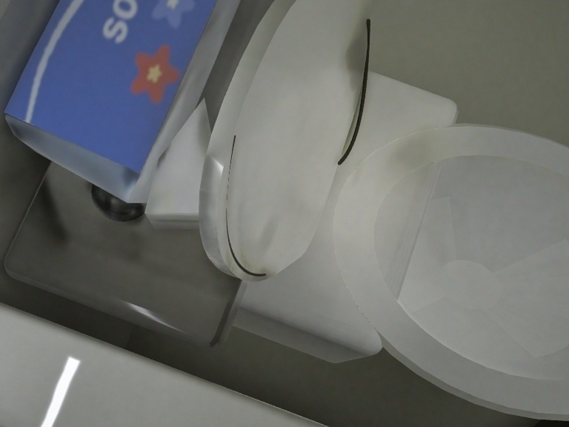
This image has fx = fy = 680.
Question: Find out if point <363, 93> is farther than 32 cm from the camera
Answer: Yep

Question: Kindly provide the distance between the white oval slab at pixel <297, 104> and point <4, 369>.
Answer: 27.3 cm

Question: From the camera's point of view, is point <230, 134> or the white oval slab at pixel <297, 104> farther away?
Answer: The white oval slab at pixel <297, 104>

Question: Find the distance between point <4, 369> and the camera.
Answer: 44.5 cm

Question: Which one is less deep in the scene, point <107, 372> or point <69, 206>?
Answer: Point <107, 372>

Question: Depth to point <106, 371>, please.
Answer: 44.7 cm

Question: Please report the distance between the lens and point <33, 124>.
Answer: 50.0 cm

